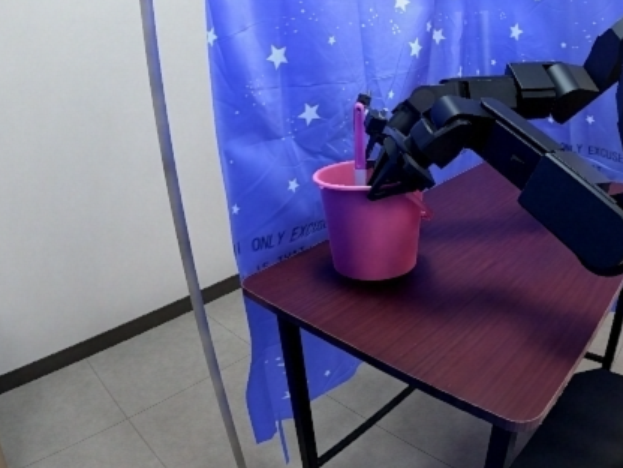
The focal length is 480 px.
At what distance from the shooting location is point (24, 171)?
5.166 ft

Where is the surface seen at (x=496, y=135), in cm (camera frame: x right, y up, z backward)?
(26.7, 13.8, -64.5)

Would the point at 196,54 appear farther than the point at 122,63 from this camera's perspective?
Yes

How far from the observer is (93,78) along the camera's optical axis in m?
1.67

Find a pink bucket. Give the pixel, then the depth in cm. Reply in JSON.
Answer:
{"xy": [349, 215], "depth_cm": 79.1}

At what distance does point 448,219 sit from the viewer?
3.581 feet

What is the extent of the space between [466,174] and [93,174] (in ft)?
4.58

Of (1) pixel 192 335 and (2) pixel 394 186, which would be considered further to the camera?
(1) pixel 192 335

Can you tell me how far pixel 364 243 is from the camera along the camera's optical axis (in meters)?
0.80

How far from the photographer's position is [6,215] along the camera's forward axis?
61.52 inches

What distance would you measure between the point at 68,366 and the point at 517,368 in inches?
73.63

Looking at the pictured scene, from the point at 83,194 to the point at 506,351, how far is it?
1668 millimetres

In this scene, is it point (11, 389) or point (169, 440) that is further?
point (11, 389)

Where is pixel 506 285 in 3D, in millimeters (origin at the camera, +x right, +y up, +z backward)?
(343, -96, -795)

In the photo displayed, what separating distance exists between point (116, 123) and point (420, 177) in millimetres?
1480

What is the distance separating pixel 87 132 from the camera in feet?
5.61

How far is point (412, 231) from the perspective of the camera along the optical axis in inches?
32.28

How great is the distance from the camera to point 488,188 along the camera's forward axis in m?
1.26
